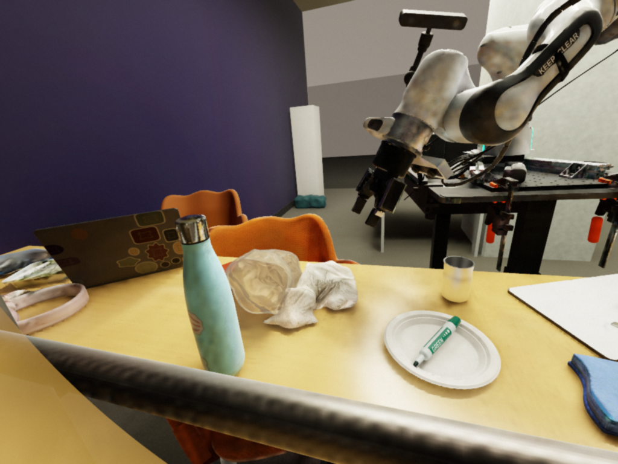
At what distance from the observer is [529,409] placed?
34.4cm

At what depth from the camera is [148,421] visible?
1.14 meters

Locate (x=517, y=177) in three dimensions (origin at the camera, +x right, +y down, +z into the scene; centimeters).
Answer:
(57.9, -15.2, 73.6)

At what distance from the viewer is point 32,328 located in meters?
0.57

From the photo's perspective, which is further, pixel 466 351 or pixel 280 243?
pixel 280 243

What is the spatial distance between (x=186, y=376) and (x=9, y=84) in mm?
1598

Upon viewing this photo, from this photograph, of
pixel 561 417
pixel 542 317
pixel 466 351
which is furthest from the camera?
pixel 542 317

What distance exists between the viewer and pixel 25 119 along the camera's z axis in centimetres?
113.9

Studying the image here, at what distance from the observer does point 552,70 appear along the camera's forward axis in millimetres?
417

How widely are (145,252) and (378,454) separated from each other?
2.528 feet

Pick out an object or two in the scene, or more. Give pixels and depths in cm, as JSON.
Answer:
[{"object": "white cloth", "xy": [324, 290], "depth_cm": 59.4}, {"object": "pink headphones", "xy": [71, 290], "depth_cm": 70.3}, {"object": "light blue bottle", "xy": [219, 344], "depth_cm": 39.1}, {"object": "laptop", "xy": [148, 254], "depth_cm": 75.0}]

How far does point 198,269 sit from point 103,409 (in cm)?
138.9

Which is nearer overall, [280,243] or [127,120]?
[280,243]

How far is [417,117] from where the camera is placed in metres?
0.49

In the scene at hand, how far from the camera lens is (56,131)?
1245 mm

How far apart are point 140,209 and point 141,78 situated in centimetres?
82.1

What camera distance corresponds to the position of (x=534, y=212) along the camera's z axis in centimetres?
77.2

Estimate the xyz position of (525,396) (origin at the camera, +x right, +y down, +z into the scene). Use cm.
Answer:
(29.5, 22.4, 36.2)
